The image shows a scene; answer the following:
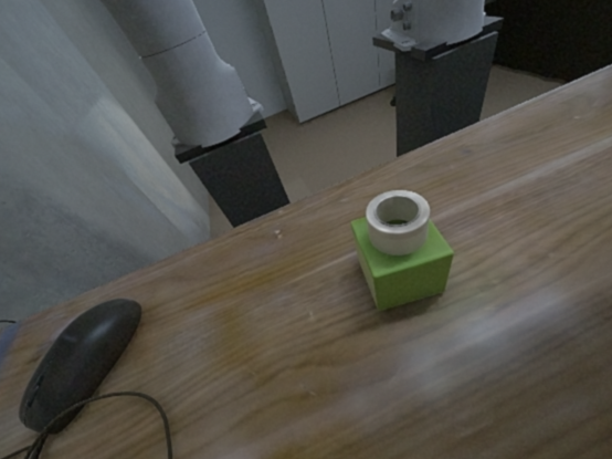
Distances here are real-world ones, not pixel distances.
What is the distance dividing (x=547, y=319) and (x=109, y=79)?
178.2 cm

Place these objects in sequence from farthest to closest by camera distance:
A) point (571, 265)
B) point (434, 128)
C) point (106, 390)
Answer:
1. point (434, 128)
2. point (106, 390)
3. point (571, 265)

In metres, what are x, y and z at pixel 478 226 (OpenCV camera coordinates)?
(0.155, -0.002, 0.229)

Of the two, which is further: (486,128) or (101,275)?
(101,275)

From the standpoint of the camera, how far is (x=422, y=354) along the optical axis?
0.174 metres

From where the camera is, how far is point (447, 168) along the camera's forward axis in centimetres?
28.9

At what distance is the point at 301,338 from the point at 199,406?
87 mm

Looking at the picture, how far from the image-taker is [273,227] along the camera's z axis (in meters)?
0.302

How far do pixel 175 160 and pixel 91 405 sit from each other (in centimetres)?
171.1

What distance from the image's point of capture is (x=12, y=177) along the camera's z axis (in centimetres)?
63.9

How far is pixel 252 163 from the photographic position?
0.517 m

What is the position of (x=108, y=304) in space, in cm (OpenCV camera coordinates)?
(-18.5, 7.2, 25.2)

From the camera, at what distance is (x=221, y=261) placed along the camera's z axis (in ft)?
0.943

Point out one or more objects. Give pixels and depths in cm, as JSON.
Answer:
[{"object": "black computer mouse", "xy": [104, 335], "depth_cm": 22.9}, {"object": "green block", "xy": [417, 270], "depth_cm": 16.9}]

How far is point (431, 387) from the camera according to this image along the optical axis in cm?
16.0

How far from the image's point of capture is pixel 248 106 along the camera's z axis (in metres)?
0.495

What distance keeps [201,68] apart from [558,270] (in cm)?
50.0

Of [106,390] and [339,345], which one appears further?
[106,390]
